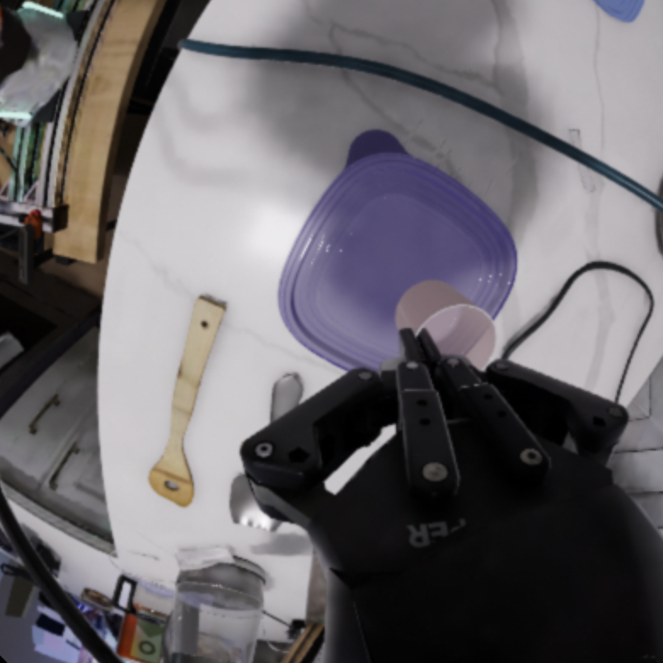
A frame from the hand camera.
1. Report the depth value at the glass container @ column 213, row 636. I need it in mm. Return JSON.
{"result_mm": 313}
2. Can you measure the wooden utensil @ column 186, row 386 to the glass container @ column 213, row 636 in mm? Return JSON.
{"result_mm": 393}
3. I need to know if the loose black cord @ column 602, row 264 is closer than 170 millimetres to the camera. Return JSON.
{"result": false}
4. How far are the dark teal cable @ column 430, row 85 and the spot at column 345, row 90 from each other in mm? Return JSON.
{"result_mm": 64}
